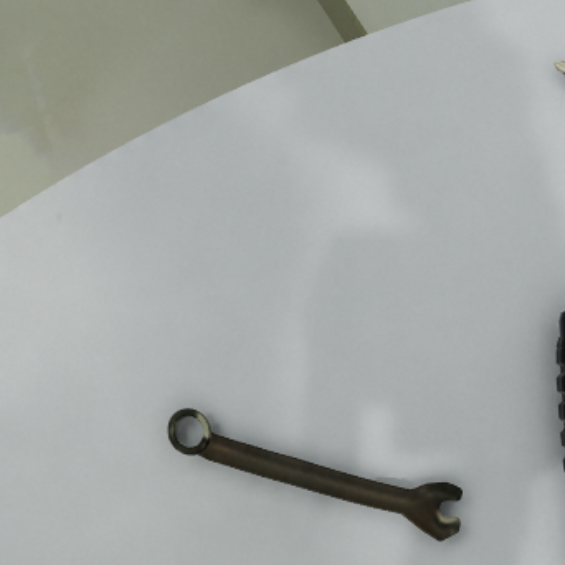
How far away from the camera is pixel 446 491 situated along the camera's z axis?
8.73 inches

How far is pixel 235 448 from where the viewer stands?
0.771 ft

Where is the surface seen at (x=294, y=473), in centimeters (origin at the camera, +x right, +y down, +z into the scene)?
(0.4, 7.6, 23.0)

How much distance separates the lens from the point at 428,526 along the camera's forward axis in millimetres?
219

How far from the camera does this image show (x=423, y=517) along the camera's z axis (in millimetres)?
220

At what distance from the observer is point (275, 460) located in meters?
0.232

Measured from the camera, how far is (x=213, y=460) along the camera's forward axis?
0.770ft

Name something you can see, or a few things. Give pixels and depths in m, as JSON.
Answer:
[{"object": "dark brown combination wrench", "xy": [357, 489], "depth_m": 0.226}]

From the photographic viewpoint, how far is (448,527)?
218mm

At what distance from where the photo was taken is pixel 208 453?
236 millimetres
